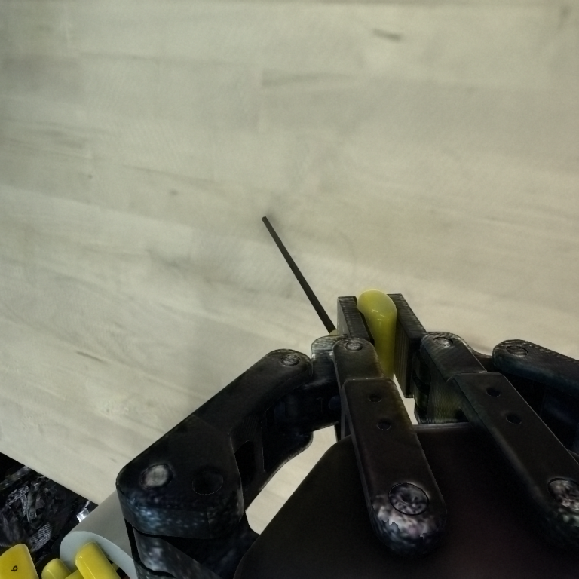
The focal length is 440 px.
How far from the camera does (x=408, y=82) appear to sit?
0.281m

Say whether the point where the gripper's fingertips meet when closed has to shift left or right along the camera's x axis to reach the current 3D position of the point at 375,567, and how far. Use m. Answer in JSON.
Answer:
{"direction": "left", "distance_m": 0.017}

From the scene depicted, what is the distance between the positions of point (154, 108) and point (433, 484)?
0.369 meters

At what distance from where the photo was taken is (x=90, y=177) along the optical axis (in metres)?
0.416

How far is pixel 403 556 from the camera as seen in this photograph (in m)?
0.069

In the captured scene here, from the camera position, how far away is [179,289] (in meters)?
0.413

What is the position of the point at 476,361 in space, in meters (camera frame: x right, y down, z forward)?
(0.049, 0.019, 0.115)

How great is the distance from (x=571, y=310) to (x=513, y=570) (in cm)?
26.3

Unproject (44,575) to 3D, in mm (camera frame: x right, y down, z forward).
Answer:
(-182, 212, 328)

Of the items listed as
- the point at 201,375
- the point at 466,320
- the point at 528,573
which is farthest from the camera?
the point at 201,375

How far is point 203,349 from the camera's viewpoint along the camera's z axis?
1.391ft

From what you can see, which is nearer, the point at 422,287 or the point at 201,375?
the point at 422,287

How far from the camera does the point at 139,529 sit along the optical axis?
81 millimetres

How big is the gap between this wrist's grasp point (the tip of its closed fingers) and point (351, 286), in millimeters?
170

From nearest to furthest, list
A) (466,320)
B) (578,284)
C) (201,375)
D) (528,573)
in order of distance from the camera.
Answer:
(528,573) → (578,284) → (466,320) → (201,375)

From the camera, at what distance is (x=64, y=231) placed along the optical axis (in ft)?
1.488

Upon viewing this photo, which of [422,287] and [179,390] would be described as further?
[179,390]

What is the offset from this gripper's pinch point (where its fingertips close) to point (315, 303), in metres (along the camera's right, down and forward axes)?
(-0.017, -0.004, 0.055)

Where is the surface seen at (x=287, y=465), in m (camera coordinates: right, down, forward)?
(-0.002, 0.169, 0.425)

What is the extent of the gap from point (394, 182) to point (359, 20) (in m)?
0.104

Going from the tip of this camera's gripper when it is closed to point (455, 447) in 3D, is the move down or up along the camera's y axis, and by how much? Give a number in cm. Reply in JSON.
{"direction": "down", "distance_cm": 2.1}

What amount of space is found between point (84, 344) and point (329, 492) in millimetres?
480

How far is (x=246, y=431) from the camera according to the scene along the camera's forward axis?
0.330ft

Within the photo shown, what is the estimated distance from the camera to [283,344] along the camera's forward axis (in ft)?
1.258

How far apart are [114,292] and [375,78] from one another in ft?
1.045

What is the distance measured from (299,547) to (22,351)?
0.586 meters
